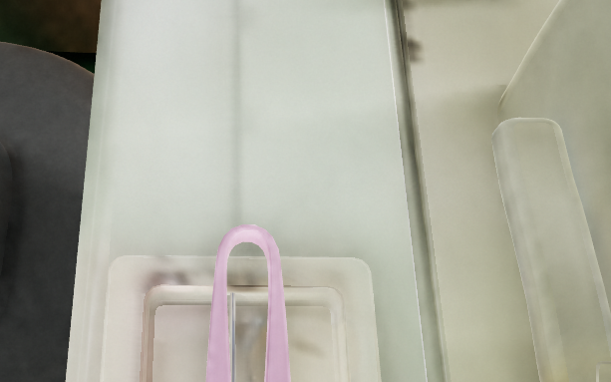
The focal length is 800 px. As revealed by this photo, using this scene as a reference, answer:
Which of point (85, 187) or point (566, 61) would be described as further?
point (85, 187)

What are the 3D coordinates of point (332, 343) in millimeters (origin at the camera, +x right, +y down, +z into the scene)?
(9, 53, 279)

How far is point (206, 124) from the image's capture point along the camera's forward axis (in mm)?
303

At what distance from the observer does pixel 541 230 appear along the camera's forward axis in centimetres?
20.7

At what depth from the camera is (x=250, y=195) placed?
0.955ft

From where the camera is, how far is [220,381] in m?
0.223

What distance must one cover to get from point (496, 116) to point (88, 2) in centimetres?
89.2

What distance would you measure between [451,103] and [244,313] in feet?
0.385

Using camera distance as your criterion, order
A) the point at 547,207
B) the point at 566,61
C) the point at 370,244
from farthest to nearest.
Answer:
the point at 370,244
the point at 566,61
the point at 547,207

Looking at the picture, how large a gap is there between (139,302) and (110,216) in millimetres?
35

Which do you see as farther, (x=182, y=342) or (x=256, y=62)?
(x=256, y=62)

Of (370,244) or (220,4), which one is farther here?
(220,4)

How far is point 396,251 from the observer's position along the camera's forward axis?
0.287 metres

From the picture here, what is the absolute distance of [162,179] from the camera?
29.0 centimetres

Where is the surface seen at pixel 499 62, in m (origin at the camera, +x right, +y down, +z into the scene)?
(0.079, -0.052, 0.333)

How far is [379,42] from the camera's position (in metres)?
0.331

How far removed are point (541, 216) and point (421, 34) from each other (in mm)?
145

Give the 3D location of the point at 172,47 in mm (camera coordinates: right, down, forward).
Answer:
(-53, -58, 319)

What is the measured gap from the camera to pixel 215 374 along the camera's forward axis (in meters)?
0.224

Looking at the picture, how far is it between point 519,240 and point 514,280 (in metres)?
0.085

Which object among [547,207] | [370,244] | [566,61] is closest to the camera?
[547,207]

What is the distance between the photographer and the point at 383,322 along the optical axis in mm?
274

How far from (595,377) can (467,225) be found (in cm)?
10.8
